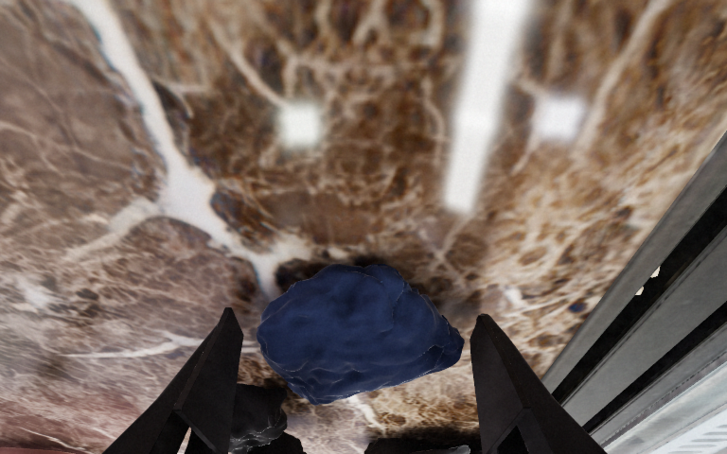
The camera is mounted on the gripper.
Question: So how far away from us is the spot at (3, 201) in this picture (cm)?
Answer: About 9.0 cm.

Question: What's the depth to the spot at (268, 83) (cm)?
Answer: About 7.0 cm.

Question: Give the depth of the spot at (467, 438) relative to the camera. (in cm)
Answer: About 21.3 cm.

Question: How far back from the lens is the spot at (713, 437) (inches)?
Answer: About 8.0 in.

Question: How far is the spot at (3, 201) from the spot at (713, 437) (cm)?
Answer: About 30.9 cm.

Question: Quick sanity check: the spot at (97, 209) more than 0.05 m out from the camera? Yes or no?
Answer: Yes.

